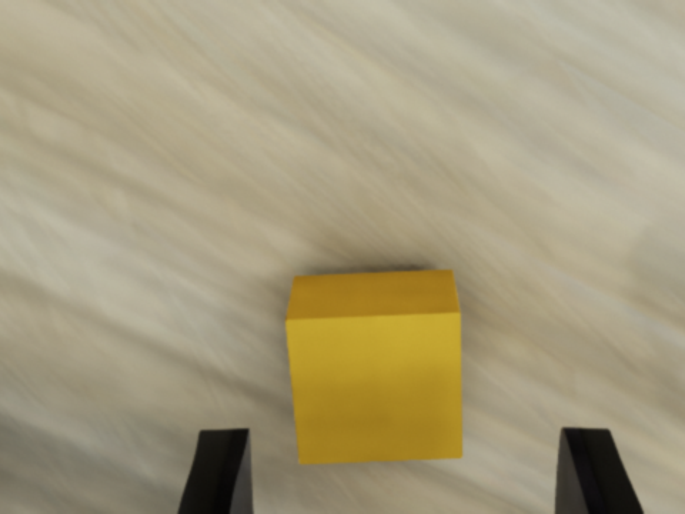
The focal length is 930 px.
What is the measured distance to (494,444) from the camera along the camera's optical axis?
0.208 meters

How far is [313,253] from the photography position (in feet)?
0.626

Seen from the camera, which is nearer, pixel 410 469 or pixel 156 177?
pixel 156 177

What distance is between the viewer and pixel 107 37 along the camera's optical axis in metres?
0.175

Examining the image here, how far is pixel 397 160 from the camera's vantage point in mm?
182

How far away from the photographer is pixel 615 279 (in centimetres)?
19.1

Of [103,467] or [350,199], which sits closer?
[350,199]

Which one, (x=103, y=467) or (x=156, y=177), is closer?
(x=156, y=177)

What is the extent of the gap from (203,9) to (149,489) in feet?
0.360

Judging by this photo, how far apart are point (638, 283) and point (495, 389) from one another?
0.038 m

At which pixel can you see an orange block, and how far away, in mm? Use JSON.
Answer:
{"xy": [398, 409], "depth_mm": 177}

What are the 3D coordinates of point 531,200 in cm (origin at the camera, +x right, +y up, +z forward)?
(3.8, 1.1, 18.5)

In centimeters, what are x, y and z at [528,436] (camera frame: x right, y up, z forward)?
(4.2, -4.0, 20.7)

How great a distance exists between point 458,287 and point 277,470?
0.061 metres

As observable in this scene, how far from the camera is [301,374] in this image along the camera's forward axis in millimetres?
174

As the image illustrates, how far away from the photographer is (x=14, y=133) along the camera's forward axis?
0.600 feet

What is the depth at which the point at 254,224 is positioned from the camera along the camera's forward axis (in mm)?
189

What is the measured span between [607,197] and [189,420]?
0.335 feet
